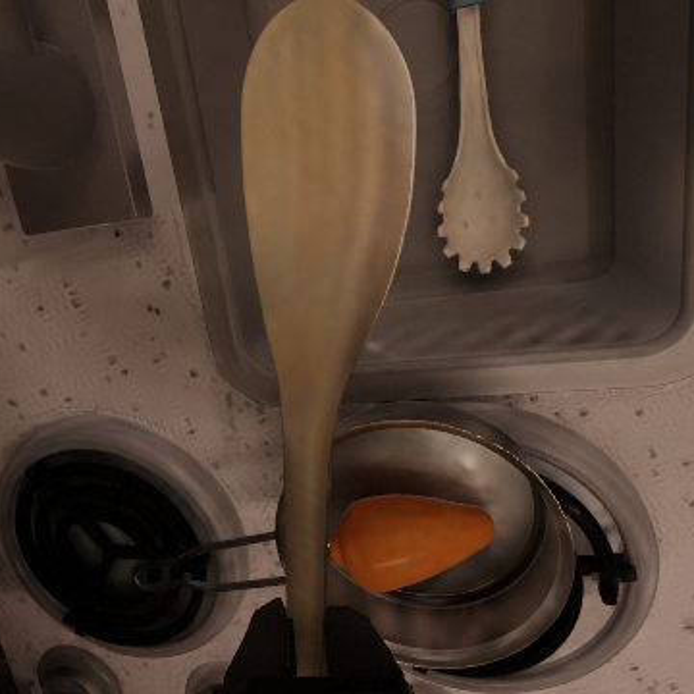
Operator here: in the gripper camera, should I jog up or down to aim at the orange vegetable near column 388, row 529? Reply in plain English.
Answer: Up, toward the orange vegetable near column 388, row 529.
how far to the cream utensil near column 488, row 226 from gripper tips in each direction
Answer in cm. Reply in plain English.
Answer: I'd say 8.7cm right, 11.6cm up and 11.9cm forward.
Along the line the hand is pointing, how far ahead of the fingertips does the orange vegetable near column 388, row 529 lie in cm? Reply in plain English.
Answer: 3.8cm.
